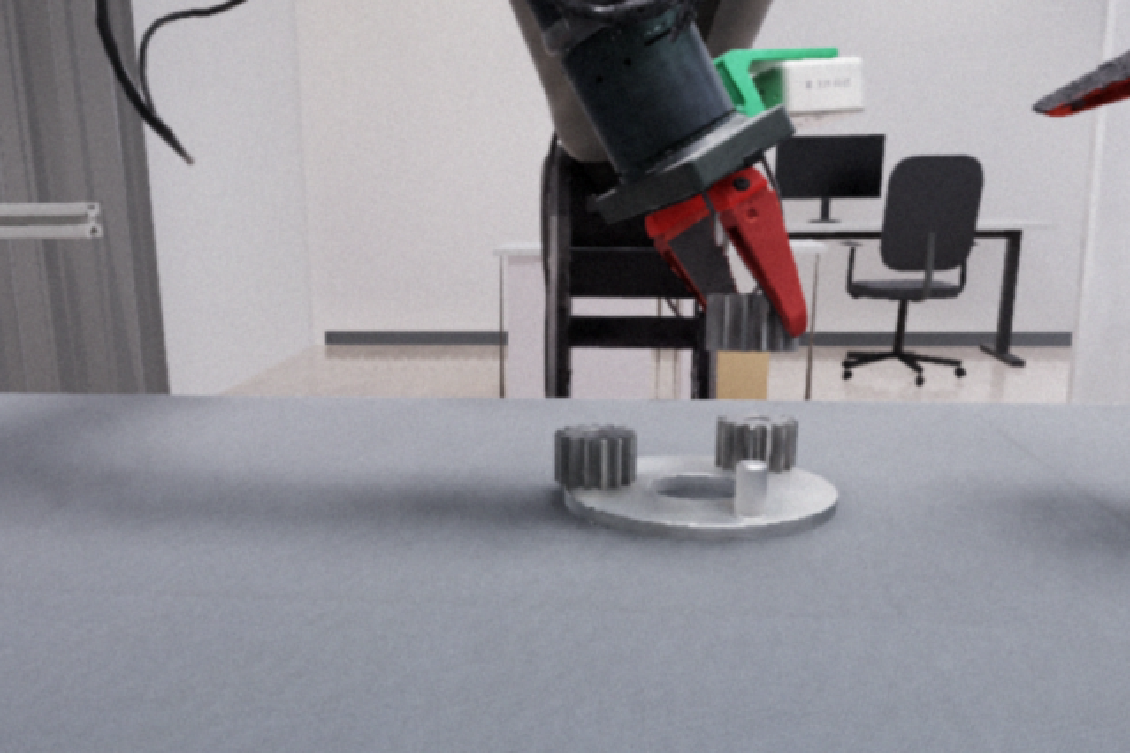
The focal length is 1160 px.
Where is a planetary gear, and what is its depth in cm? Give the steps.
Pixel: (724, 319)
Edges: (705, 322), (779, 322)
Apparent size = 779 - 705 = 74 px
Real size ≈ 3.4 cm
Depth = focal length * real size / apparent size = 1160 * 3.4 / 74 = 53.3 cm
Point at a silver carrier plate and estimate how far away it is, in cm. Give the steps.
Pixel: (665, 518)
Edges: (564, 498), (838, 498)
Apparent size = 838 - 564 = 274 px
Real size ≈ 13.5 cm
Depth = focal length * real size / apparent size = 1160 * 13.5 / 274 = 57.2 cm
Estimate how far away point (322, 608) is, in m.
0.457
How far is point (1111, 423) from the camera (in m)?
0.759
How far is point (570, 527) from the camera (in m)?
0.557
